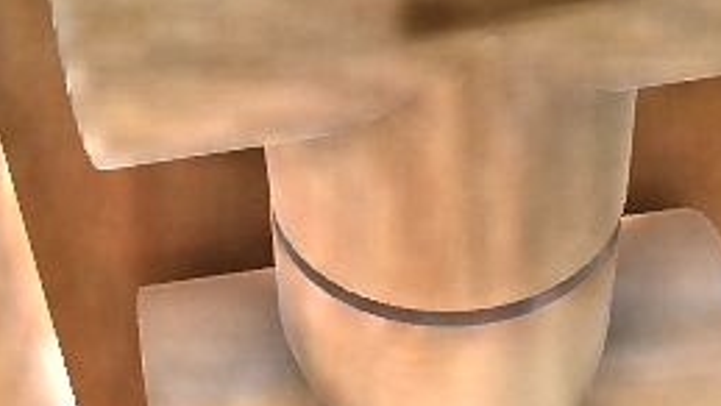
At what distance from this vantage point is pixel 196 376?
154mm

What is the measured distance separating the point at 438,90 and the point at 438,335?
0.028m

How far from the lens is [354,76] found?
0.116 meters

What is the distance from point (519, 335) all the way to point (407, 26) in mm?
38

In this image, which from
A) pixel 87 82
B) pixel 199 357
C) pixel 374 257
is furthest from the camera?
pixel 199 357

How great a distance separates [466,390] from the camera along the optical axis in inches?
5.68

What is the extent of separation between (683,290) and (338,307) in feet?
0.130

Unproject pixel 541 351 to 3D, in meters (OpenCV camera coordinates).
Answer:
(0.017, 0.014, 0.144)

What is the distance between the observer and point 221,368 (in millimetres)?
154

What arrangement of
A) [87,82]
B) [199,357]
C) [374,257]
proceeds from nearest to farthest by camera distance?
[87,82] < [374,257] < [199,357]

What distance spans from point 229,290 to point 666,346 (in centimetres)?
4.5

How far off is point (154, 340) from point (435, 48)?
0.178ft

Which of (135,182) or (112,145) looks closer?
(112,145)

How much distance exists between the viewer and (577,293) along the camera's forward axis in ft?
0.465

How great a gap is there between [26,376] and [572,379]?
5.1 cm

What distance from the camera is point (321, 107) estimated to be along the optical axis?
0.119 meters

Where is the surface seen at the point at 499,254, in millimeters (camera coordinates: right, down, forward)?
(12, 4, 132)

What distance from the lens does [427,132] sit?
0.122 metres

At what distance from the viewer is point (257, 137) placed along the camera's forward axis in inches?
4.80

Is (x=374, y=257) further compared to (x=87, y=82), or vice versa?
(x=374, y=257)

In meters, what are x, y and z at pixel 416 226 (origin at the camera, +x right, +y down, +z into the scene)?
(0.005, 0.002, 0.130)

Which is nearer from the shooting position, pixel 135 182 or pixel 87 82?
pixel 87 82

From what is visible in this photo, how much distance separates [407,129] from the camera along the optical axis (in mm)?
122
